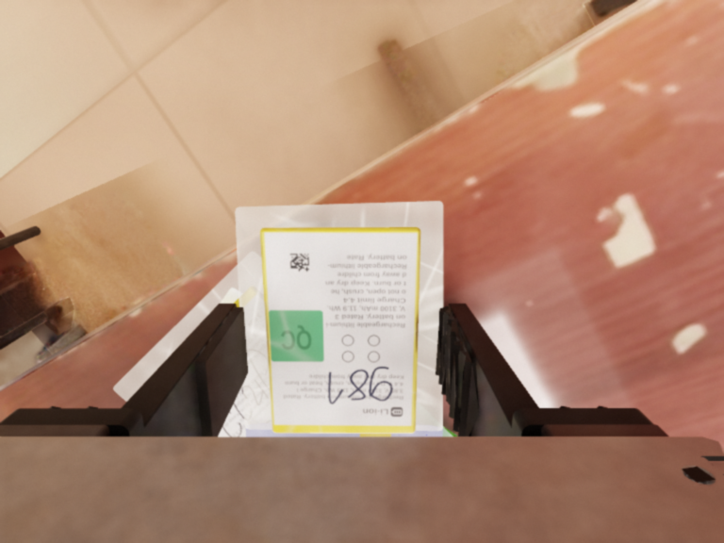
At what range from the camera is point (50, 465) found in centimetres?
8.0

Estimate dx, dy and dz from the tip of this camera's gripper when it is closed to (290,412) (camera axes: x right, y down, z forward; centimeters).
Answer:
(-2.1, 3.0, 1.0)

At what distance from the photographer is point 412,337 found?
0.182 meters

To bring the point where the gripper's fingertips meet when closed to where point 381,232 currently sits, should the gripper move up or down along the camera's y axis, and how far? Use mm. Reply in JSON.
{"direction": "up", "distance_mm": 40}

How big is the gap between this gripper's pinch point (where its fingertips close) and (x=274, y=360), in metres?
0.028

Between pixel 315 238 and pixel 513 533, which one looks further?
pixel 315 238

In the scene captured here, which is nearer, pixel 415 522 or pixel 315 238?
pixel 415 522

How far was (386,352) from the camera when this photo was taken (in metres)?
0.184

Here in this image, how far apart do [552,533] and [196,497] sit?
0.051 metres

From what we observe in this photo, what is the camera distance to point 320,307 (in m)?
0.179

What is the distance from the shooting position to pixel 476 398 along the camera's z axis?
0.436 ft

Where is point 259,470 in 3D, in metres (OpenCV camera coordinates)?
(-0.017, 0.032, 0.078)

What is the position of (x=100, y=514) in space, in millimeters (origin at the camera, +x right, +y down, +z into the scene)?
(-37, 35, 69)

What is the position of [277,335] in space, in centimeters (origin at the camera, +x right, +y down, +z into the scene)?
(-3.2, 2.4, 18.3)

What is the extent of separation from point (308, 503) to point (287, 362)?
116mm

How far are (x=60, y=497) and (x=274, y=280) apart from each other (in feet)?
0.359

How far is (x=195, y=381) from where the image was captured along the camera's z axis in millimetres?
135

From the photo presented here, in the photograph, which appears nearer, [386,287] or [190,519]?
[190,519]

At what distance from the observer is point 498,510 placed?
0.230 ft

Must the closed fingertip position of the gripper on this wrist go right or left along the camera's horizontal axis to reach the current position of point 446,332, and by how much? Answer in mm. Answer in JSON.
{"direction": "right", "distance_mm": 36}

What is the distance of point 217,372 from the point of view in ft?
0.477

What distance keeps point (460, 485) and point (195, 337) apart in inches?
3.91

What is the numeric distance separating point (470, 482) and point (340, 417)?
0.121m

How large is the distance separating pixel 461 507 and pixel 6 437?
80 mm

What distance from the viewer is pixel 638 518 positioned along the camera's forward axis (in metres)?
0.069
